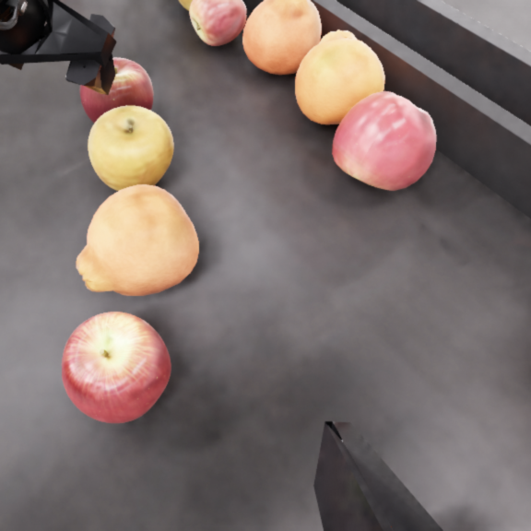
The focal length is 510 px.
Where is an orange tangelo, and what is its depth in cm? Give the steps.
Location: (140, 233)
Edges: (87, 234), (199, 247)
Span in pixels = √((199 - 87)² + (247 - 234)²) = 113 px
Real span ≈ 9.2 cm
Depth = focal length · real span / span in pixels = 510 · 9.2 / 113 = 41.5 cm
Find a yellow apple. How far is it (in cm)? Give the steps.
Location: (118, 151)
Edges: (88, 152), (173, 141)
Span in pixels = √((173 - 88)² + (152 - 141)²) = 86 px
Real span ≈ 8.2 cm
Depth = focal length · real span / span in pixels = 510 · 8.2 / 86 = 48.6 cm
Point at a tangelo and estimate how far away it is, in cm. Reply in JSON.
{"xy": [354, 67], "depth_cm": 52.5}
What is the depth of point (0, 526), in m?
0.351
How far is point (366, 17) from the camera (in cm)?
70.0
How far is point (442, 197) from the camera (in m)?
0.544
